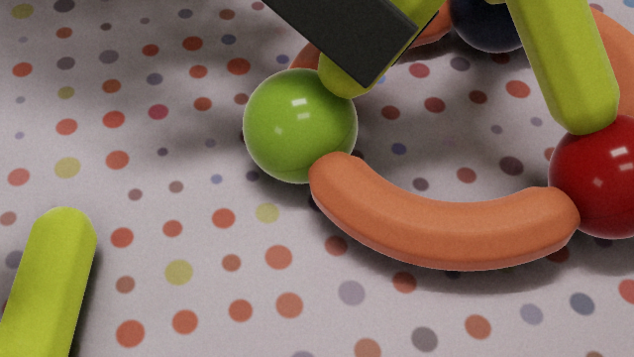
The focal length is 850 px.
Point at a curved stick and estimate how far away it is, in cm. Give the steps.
Location: (451, 239)
Edge pixels: (313, 197), (568, 240)
Size in the image = √((568 - 313)² + (240 - 197)²) = 259 px
Real size ≈ 7.0 cm
Distance from the camera = focal length · real size / size in the image = 850 · 7.0 / 259 = 23.0 cm
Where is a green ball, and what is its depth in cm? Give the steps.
Location: (319, 126)
Edge pixels: (267, 78), (320, 156)
Size in the image = √((320 - 267)² + (156 - 78)²) = 94 px
Real size ≈ 2.9 cm
Distance from the camera = focal length · real size / size in the image = 850 · 2.9 / 94 = 26.2 cm
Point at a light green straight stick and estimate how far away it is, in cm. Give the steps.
Location: (39, 295)
Edge pixels: (15, 276), (83, 294)
Size in the image = √((83 - 15)² + (294 - 276)²) = 70 px
Real size ≈ 1.8 cm
Distance from the camera = focal length · real size / size in the image = 850 · 1.8 / 70 = 21.9 cm
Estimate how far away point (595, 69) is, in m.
0.22
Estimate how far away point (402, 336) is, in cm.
22.9
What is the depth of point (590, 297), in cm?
23.8
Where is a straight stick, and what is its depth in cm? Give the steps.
Location: (577, 51)
Edge pixels: (533, 72), (603, 45)
Size in the image = √((603 - 533)² + (72 - 45)²) = 75 px
Real size ≈ 1.9 cm
Distance from the camera = focal length · real size / size in the image = 850 · 1.9 / 75 = 21.5 cm
